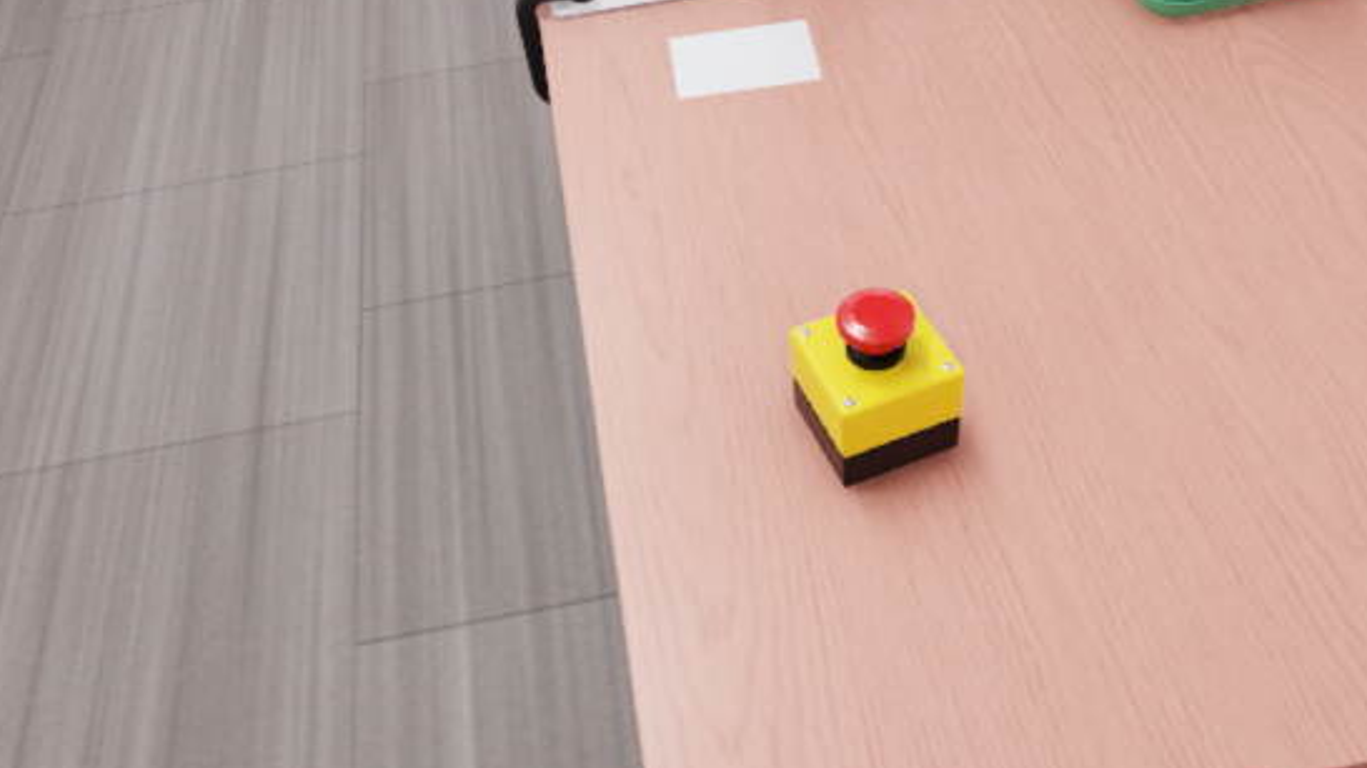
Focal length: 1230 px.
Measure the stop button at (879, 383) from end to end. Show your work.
Real size ≈ 8.7 cm
Edge pixels: (808, 425), (946, 345)
Size in the image = sqrt((946 - 808)^2 + (425 - 345)^2) = 160 px
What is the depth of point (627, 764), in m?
1.370
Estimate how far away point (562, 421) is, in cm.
168.4
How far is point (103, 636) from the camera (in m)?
1.521
